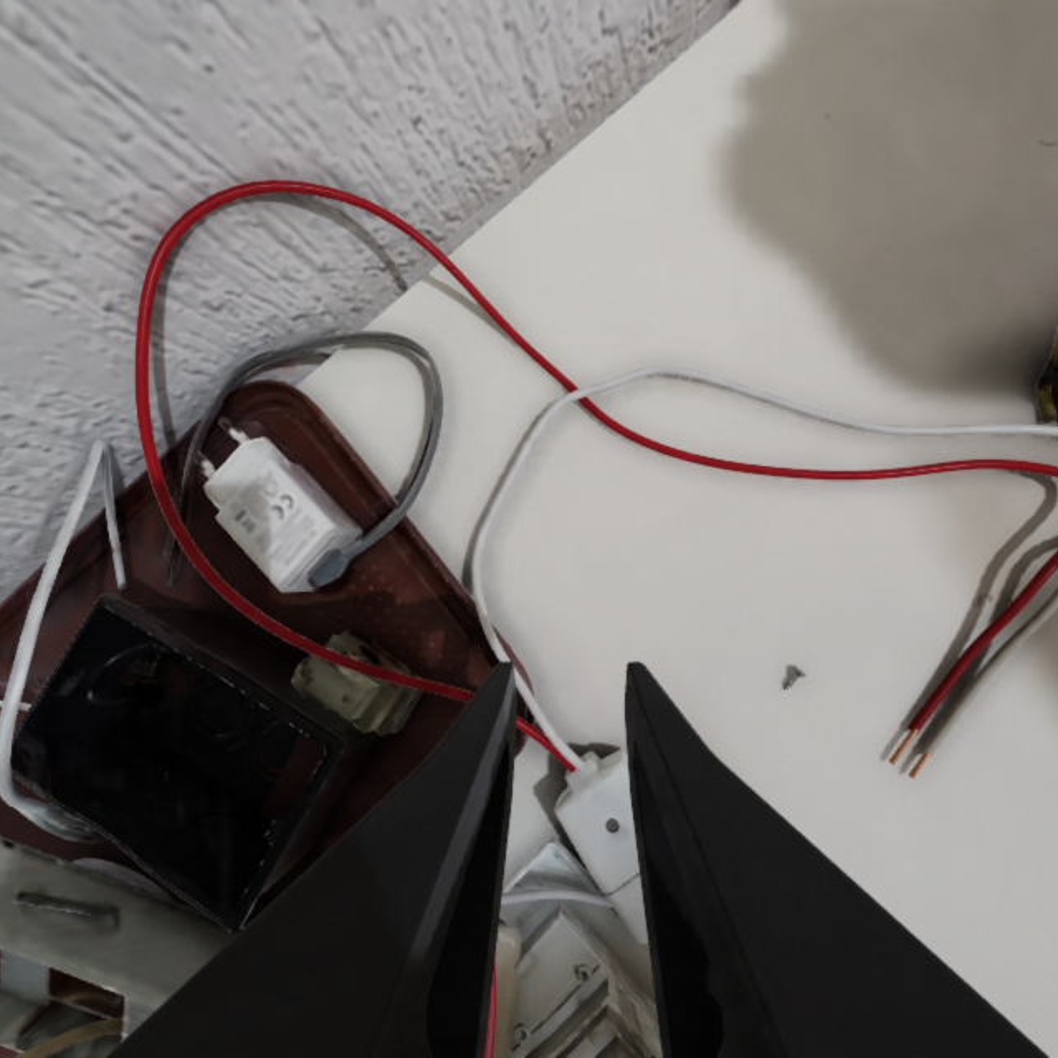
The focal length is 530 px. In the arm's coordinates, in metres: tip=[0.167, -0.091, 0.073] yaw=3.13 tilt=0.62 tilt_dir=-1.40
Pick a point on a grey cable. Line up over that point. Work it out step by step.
Grey cable: pixel (432, 448)
Spot straight below the gripper: (601, 635)
Gap right in the image ≈ -0.063 m
Gap up in the image ≈ 0.070 m
Image right, in the arm's axes = (cos(yaw), sin(yaw)) = (cos(3.13), sin(3.13)) = (-1.000, 0.012)
Image up, in the arm's axes = (-sin(yaw), cos(yaw)) = (-0.012, -1.000)
Move = gap right × image right + gap up × image up = -0.063 × (-1.000, 0.012) + 0.070 × (-0.012, -1.000) = (0.062, -0.071) m
Goal = tip + move = (0.167, -0.091) + (0.062, -0.071) = (0.229, -0.162) m
Length of the move = √(0.062² + (-0.071)²) = 0.094 m
Lined up to begin with (within 0.02 m)? 0.094 ≥ 0.02, so no
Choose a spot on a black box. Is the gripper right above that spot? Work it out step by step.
Black box: pixel (154, 802)
Spot straight below the gripper: (601, 635)
Gap right in the image ≈ -0.154 m
Gap up in the image ≈ -0.055 m
Image right, in the arm's axes = (cos(yaw), sin(yaw)) = (cos(3.13), sin(3.13)) = (-1.000, 0.012)
Image up, in the arm's axes = (-sin(yaw), cos(yaw)) = (-0.012, -1.000)
Move = gap right × image right + gap up × image up = -0.154 × (-1.000, 0.012) + (-0.055) × (-0.012, -1.000) = (0.155, 0.053) m
Goal = tip + move = (0.167, -0.091) + (0.155, 0.053) = (0.322, -0.038) m
Length of the move = √(0.155² + 0.053²) = 0.164 m
Lined up (within 0.02 m)? 0.164 ≥ 0.02, so no
